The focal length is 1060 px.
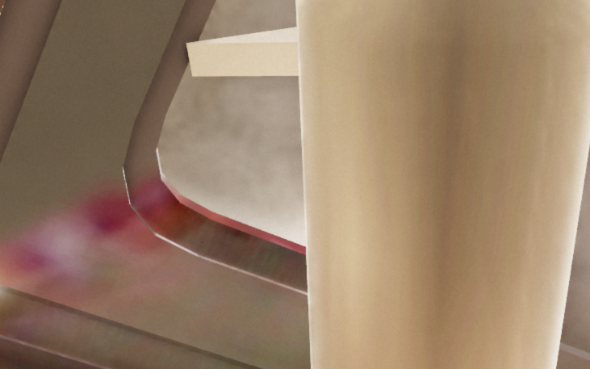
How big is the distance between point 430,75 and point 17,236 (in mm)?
174

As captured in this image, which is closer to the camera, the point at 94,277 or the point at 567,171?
the point at 567,171

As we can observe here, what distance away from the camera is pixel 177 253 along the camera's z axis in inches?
8.55

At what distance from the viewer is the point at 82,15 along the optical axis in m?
0.197

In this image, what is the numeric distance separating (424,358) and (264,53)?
0.140 metres

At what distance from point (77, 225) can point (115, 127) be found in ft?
0.072

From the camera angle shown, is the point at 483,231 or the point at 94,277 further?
the point at 94,277

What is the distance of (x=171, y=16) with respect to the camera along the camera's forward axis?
19.8cm

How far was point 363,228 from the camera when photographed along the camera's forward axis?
0.185 ft

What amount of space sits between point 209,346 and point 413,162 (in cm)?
17.9

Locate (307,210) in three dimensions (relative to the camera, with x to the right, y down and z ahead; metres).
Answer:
(0.001, 0.001, 0.059)

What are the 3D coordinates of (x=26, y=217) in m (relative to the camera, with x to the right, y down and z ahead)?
(-0.052, 0.007, 0.211)

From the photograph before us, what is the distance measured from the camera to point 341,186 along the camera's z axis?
5.6 centimetres

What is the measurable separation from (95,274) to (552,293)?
6.59 inches

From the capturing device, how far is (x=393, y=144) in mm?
53

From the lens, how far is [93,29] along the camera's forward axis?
0.649ft

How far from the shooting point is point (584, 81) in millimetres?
52

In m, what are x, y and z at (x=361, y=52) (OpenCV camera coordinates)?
(0.003, -0.006, 0.050)

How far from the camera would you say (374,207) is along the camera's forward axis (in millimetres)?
55

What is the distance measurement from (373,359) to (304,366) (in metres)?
0.171

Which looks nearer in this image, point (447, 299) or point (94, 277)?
point (447, 299)
